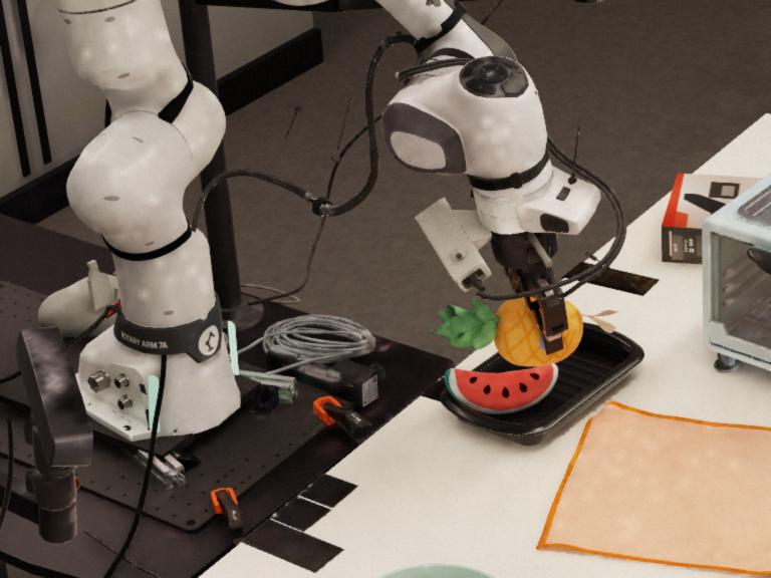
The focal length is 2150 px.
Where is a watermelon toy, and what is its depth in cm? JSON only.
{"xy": [533, 387], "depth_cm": 249.1}
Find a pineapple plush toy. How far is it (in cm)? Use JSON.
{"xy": [508, 336], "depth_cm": 237.7}
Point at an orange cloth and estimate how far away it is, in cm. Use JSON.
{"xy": [652, 459], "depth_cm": 240.3}
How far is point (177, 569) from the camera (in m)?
2.36
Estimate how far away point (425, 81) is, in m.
2.25
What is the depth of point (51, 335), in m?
1.84
